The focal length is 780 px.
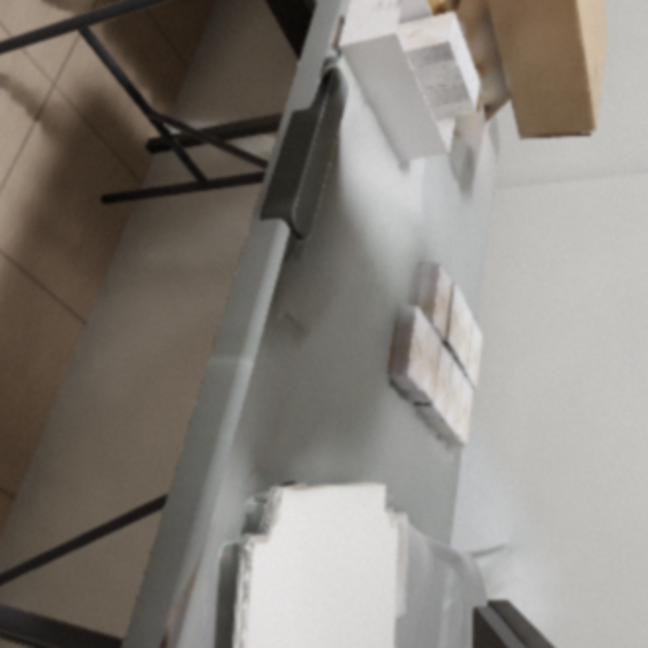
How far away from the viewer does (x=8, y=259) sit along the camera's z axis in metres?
1.537

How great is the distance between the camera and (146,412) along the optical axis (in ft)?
5.094

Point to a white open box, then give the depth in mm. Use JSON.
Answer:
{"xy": [367, 28], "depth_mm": 855}

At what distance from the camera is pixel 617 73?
1.541 metres

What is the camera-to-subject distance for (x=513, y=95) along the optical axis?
1080mm

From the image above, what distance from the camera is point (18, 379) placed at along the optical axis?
156.1 centimetres

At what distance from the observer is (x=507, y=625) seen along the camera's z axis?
0.458ft

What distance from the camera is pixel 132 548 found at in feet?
4.594
